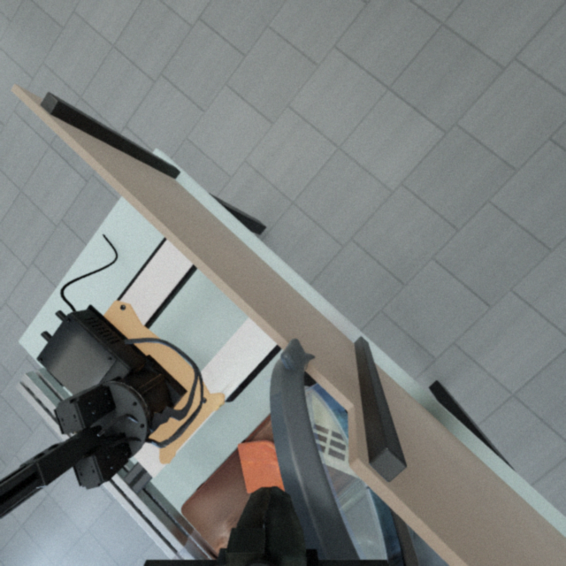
Need the farther of pixel x=425, y=298 and pixel x=112, y=111 from the camera. Format: JSON Answer: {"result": "pixel x=112, y=111"}
Work out whether pixel x=385, y=561 or pixel x=375, y=120 is the more distant one. Format: JSON Answer: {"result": "pixel x=375, y=120"}
Range to pixel x=261, y=39? [metres] Format: JSON Answer: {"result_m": 1.36}
What distance is pixel x=371, y=53 from the camera at? [metres] Format: JSON Answer: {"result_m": 1.27}
How far are pixel x=375, y=120 and pixel x=425, y=298 from each other? [metres] Format: JSON Answer: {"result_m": 0.78}
Please report the distance between the lens and pixel x=522, y=42. [metres] Format: JSON Answer: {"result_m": 1.16}
What distance is there between pixel x=522, y=42 and pixel x=261, y=39? [metres] Format: JSON Answer: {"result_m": 1.05}
